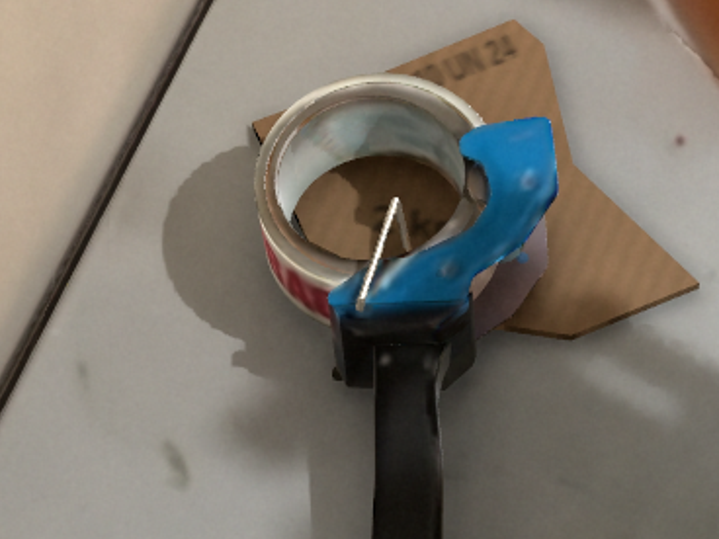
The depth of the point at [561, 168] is 1250 mm.
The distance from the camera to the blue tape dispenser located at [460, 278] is 1153 mm.
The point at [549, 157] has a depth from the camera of 1173 mm.
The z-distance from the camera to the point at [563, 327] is 1209 mm.
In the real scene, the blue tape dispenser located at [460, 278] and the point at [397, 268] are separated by 25 mm, point to point.
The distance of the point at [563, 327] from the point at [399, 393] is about 94 mm.
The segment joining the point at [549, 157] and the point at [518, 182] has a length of 17 mm.
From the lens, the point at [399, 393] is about 1149 mm away.
